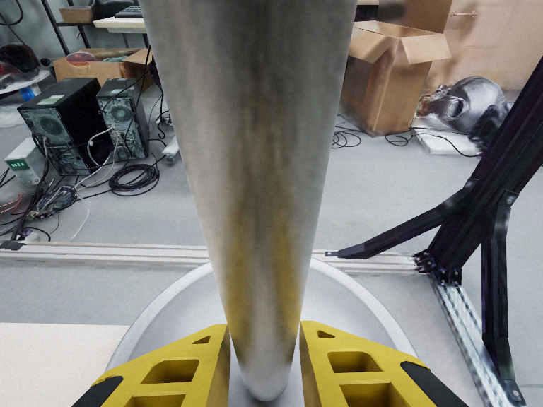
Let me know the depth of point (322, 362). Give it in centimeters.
6.3 centimeters
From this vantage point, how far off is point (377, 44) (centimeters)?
138.3 centimeters
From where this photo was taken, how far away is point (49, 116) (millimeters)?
1153 millimeters
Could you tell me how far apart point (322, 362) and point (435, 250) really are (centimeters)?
97.1 centimeters
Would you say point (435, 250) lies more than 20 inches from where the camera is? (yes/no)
yes
